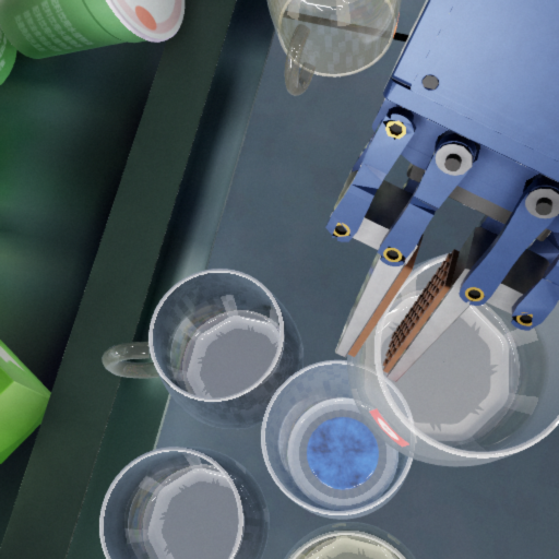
Q: Of point (503, 179) and point (358, 307), which one is farther from the camera?
A: point (358, 307)
Q: In this picture, how far from the camera is point (555, 256)?
A: 278 mm
Q: what depth is point (351, 226) at
A: 263 mm
